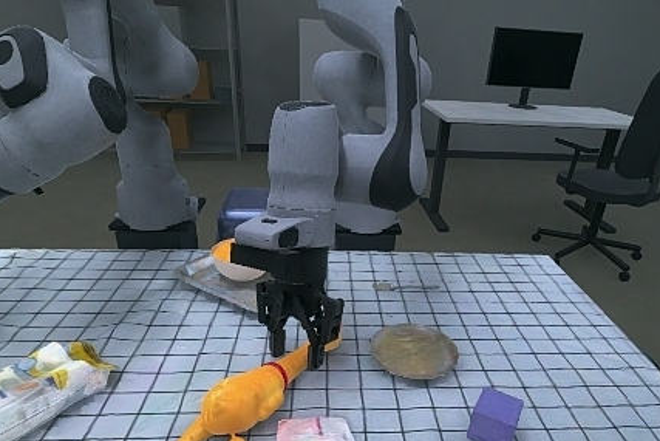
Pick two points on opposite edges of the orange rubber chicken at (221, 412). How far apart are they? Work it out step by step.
True size ≈ 6.0 cm
Edges: (204, 397), (243, 431)
Size in pixels = √((243 - 204)² + (431 - 397)²) = 52 px
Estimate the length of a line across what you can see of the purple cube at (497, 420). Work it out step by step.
True size ≈ 4.9 cm
Edges: (473, 412), (515, 426)
Size in pixels = √((515 - 473)² + (426 - 412)²) = 44 px
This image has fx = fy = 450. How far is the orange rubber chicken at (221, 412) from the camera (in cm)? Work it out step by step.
Distance = focal length × true size / size in pixels = 450 × 6.0 / 52 = 51.9 cm
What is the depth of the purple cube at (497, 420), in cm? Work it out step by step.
Distance = focal length × true size / size in pixels = 450 × 4.9 / 44 = 50.1 cm
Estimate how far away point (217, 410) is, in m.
0.494
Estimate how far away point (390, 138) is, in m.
0.576
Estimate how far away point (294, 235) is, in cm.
53.3
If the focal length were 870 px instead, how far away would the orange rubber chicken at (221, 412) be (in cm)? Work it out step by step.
Distance = focal length × true size / size in pixels = 870 × 6.0 / 52 = 100.4 cm
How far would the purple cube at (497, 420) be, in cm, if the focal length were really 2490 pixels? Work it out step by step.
Distance = focal length × true size / size in pixels = 2490 × 4.9 / 44 = 277.3 cm
